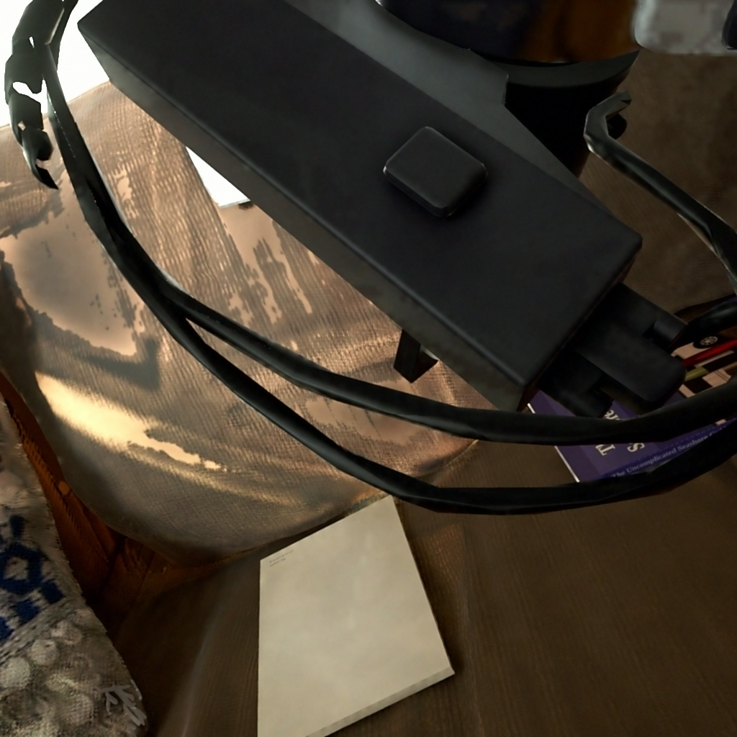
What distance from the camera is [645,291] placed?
56.5 cm

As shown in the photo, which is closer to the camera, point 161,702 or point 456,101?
point 456,101

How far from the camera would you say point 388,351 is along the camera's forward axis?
20.77 inches

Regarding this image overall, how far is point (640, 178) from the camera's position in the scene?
0.439 feet

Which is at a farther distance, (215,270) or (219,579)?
(219,579)

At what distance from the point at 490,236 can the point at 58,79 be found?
4.98 inches

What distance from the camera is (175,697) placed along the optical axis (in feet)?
1.527

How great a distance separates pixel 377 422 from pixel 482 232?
43.1 cm

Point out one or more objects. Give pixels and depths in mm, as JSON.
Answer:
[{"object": "thin cream book", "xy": [376, 615], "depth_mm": 429}]

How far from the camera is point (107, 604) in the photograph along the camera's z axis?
645 millimetres

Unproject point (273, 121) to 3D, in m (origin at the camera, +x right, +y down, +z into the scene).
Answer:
(-0.020, -0.052, 0.136)

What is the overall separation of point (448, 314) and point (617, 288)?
0.032m

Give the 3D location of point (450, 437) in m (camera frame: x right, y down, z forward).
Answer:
(0.072, 0.061, 0.569)

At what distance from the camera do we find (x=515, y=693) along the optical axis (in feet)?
1.114

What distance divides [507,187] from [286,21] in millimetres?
67

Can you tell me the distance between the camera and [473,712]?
0.354 metres

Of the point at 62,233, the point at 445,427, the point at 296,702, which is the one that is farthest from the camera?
the point at 62,233

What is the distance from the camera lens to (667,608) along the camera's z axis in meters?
0.350
